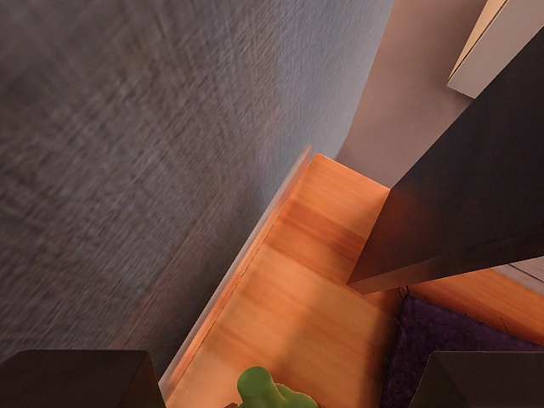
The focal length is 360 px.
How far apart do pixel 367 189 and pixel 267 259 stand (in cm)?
6.9

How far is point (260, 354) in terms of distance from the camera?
0.17 m

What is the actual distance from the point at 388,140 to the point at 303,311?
687mm

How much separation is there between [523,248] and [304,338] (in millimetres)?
125

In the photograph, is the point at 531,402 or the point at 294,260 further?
the point at 294,260

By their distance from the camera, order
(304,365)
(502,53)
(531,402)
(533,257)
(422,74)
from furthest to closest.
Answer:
1. (422,74)
2. (502,53)
3. (304,365)
4. (533,257)
5. (531,402)

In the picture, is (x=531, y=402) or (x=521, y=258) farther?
(x=521, y=258)

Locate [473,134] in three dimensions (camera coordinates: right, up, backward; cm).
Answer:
(6.1, 2.1, -10.7)

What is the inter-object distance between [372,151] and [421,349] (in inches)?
26.16

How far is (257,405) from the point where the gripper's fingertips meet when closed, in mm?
31

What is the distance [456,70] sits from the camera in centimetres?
75.3

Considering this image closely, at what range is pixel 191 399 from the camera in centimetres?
16.6

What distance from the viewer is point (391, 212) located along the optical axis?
17.0 centimetres

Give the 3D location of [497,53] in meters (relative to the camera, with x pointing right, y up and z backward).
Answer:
(0.421, 0.281, -0.665)

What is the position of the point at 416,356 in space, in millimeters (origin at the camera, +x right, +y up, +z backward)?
(65, -69, -161)

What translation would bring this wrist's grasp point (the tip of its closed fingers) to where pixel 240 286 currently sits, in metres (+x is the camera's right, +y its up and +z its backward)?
(-0.017, 0.043, -0.038)

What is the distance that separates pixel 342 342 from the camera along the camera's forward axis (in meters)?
0.17

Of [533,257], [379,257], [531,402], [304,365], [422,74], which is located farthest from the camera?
[422,74]

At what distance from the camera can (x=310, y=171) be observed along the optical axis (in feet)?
0.67

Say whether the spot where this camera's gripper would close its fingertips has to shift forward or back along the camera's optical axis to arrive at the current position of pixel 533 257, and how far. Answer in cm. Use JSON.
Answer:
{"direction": "back", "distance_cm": 7.6}

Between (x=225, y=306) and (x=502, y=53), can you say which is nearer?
(x=225, y=306)

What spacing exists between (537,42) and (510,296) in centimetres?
13.9

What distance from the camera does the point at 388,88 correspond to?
32.93 inches

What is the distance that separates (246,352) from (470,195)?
127 mm

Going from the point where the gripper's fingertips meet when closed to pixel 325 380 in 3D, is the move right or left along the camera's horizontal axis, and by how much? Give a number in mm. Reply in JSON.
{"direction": "right", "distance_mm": 24}

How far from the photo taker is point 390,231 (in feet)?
0.50

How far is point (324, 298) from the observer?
0.18 metres
